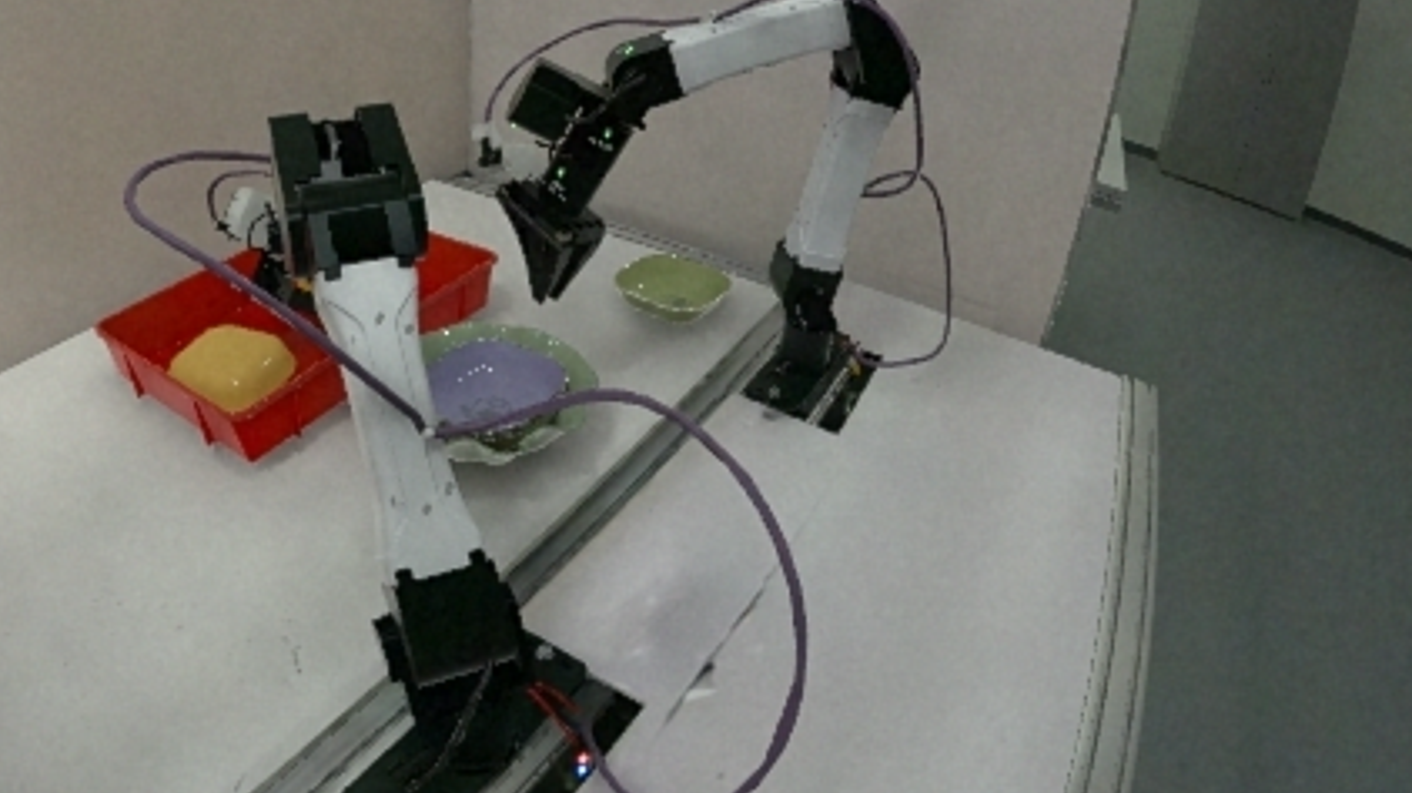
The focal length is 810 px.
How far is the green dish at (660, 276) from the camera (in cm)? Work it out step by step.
Actual size ≈ 14.8 cm
Edge pixels: (619, 270), (719, 303)
Size in pixels = sqrt((719 - 619)^2 + (303 - 270)^2) = 105 px
Depth = focal length * actual size / size in pixels = 810 * 14.8 / 105 = 114.2 cm
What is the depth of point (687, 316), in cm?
103.2
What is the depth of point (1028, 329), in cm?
104.6
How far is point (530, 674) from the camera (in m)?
0.471
